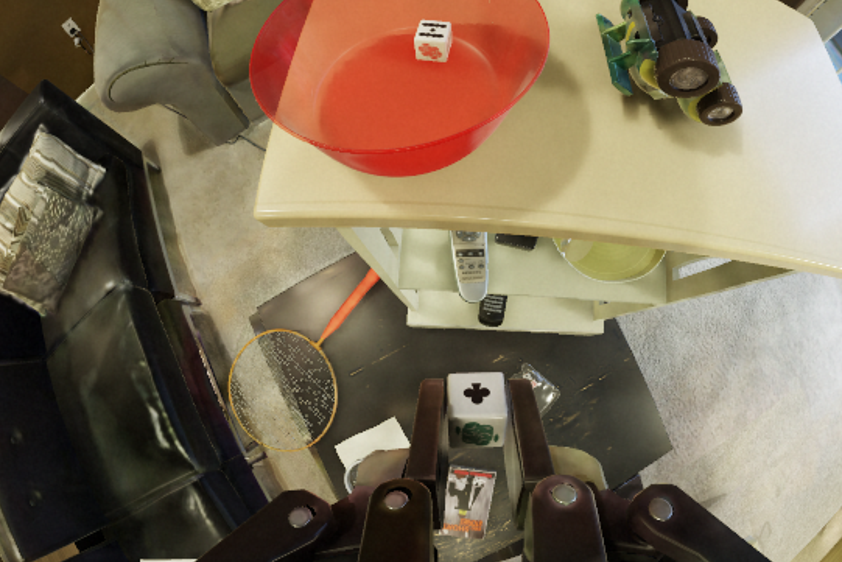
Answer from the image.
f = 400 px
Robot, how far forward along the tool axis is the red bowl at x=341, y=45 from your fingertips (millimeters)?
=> The approach-axis offset between the TCP and the red bowl at x=341, y=45 is 123 millimeters.
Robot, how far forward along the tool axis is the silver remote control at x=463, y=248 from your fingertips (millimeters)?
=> The approach-axis offset between the TCP and the silver remote control at x=463, y=248 is 389 millimeters.
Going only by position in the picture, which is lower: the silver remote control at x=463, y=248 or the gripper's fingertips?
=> The gripper's fingertips are lower in the picture.
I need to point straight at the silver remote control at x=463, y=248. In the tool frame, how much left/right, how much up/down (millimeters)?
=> The alignment correction needed for the silver remote control at x=463, y=248 in the end effector's frame is 6 millimeters left and 72 millimeters down.
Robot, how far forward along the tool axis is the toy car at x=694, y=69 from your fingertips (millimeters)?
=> The approach-axis offset between the TCP and the toy car at x=694, y=69 is 72 millimeters.
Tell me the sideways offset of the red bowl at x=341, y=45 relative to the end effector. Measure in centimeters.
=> The lateral shift required before the jaws line up with the red bowl at x=341, y=45 is 6.7 centimeters left.
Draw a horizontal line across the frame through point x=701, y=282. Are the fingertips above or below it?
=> The fingertips appear below point x=701, y=282 in the frame.
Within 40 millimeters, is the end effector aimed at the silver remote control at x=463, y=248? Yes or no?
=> no
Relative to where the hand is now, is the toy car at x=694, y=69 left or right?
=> To line up with the toy car at x=694, y=69, the gripper must shift right.
